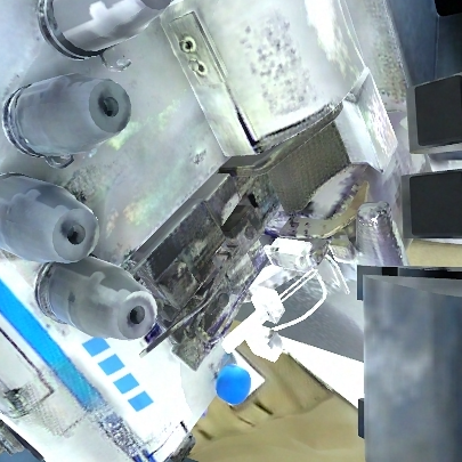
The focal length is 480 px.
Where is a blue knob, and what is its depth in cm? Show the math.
Position in the image: (236, 388)
Endpoints: (225, 401), (242, 367)
Apparent span = √((242 − 225)² + (401 − 367)²) = 38 px
True span ≈ 1.6 cm
Distance = focal length × true span ÷ apparent span = 480 × 1.6 ÷ 38 = 20.2 cm
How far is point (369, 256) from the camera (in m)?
0.208
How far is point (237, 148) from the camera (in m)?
0.201
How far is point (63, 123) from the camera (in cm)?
12.6
